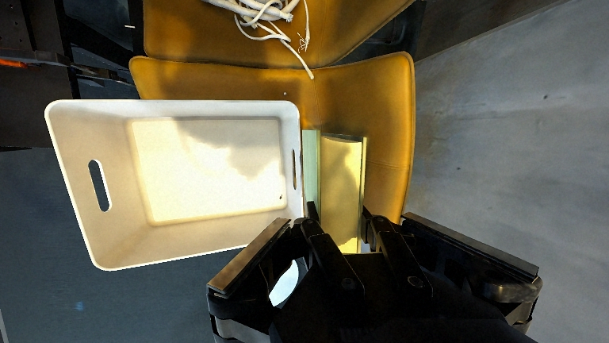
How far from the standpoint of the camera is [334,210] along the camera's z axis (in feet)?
0.46

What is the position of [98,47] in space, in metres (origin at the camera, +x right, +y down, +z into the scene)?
(-0.678, -0.409, 0.587)

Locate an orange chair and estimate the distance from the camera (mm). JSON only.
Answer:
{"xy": [217, 35], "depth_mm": 410}

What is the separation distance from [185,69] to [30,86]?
10.17 inches

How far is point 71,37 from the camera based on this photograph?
506 mm

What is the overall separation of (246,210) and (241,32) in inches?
17.77

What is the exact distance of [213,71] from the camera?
412mm

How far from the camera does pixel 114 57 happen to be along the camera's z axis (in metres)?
0.65

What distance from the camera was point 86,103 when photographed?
275 mm

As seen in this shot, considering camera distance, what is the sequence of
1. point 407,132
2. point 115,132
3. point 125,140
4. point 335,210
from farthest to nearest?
point 125,140 → point 115,132 → point 407,132 → point 335,210

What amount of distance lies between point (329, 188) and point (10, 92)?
1.980ft

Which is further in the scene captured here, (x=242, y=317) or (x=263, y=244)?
(x=263, y=244)

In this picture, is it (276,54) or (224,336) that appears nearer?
(224,336)

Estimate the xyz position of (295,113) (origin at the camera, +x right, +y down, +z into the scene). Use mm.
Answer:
(-19, -118, 362)

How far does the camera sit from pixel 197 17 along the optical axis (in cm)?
40.1

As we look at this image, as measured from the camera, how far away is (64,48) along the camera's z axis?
33.0 centimetres

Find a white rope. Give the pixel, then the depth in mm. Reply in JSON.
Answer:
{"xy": [251, 12], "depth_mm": 404}

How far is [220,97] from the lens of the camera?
439 mm

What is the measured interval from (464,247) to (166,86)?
54.8 cm

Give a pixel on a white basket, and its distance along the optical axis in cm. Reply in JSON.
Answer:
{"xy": [172, 210], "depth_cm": 46.8}
